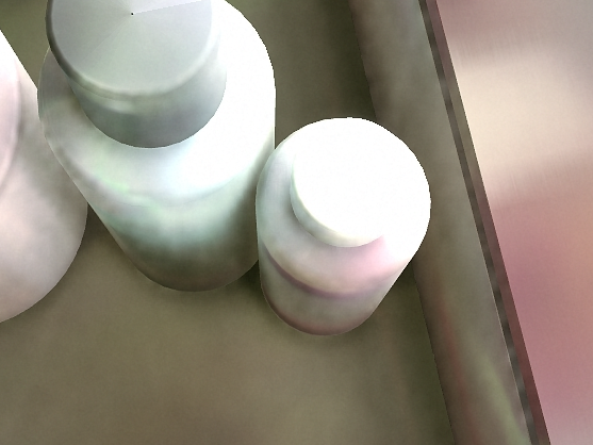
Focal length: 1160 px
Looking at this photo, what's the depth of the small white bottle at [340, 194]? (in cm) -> ~29.8 cm.
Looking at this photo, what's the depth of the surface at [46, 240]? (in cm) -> ~41.0 cm.
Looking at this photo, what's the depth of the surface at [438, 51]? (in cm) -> ~37.0 cm.
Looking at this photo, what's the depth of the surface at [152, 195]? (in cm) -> ~29.8 cm.
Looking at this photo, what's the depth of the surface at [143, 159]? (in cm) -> ~29.3 cm.
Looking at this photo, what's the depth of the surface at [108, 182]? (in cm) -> ~29.6 cm.
